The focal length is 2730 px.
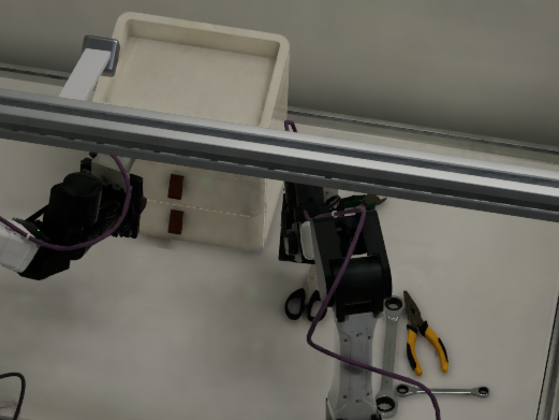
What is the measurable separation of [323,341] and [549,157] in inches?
22.10

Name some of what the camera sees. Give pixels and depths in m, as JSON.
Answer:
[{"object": "black handled scissors", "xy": [303, 293], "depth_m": 4.217}, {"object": "yellow handled pliers", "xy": [412, 312], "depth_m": 4.199}, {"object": "small silver wrench", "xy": [447, 391], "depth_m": 4.091}, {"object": "large silver wrench", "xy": [391, 342], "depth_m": 4.152}]

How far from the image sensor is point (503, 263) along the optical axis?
428.6cm

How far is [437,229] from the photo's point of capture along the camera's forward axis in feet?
14.221

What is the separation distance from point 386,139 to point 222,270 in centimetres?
40.0

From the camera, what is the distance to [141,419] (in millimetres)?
4045

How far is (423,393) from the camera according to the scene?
4.091 metres

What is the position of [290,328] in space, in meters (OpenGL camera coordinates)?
(0.016, -0.180, -4.179)

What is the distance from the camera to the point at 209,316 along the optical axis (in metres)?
4.192

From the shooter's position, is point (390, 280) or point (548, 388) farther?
point (548, 388)

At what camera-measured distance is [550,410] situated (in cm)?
410.7

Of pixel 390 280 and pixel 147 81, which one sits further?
pixel 147 81

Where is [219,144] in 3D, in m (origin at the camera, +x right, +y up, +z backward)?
(-0.065, 0.071, -2.959)

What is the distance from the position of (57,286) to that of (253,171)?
1.301 metres

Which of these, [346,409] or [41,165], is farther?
[41,165]

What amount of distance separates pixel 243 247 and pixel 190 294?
0.408ft

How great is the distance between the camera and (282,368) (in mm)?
4122

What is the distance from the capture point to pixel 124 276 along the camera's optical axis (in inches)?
167.12
